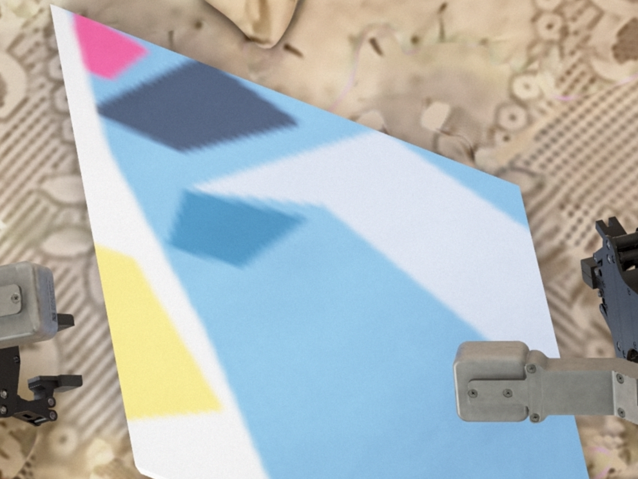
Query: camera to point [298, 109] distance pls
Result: approx. 1.33 meters
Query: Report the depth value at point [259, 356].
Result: approx. 1.29 meters
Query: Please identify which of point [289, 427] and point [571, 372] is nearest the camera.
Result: point [571, 372]
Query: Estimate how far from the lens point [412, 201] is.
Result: approx. 1.32 meters
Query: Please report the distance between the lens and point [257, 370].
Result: approx. 1.29 meters
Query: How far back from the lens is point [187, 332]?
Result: approx. 1.29 meters
